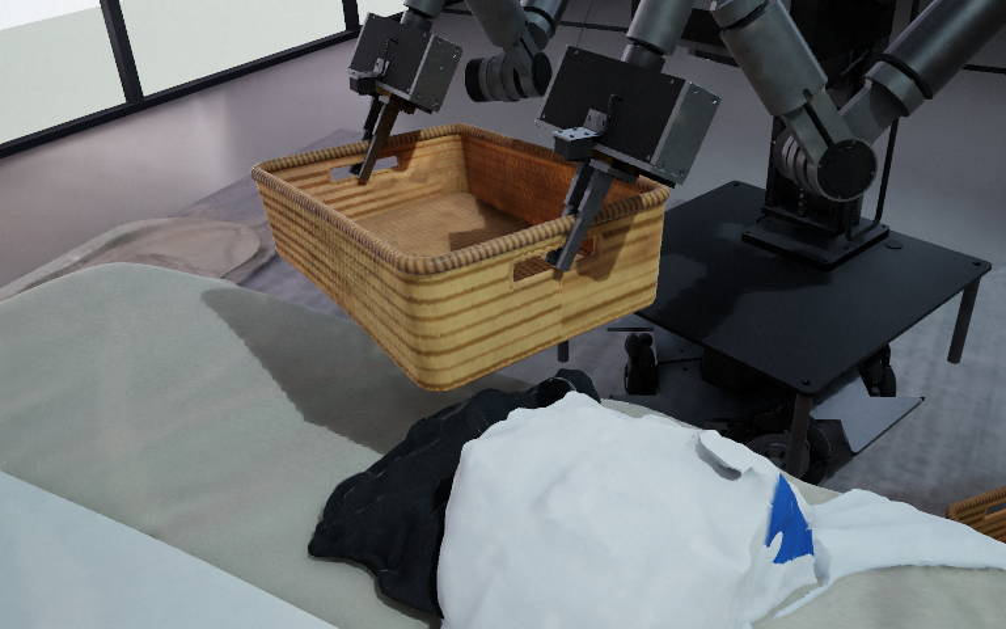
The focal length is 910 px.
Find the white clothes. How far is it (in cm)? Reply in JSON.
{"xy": [688, 531], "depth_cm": 65.9}
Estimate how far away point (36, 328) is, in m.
1.156
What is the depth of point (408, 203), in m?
1.146
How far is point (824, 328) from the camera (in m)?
1.296
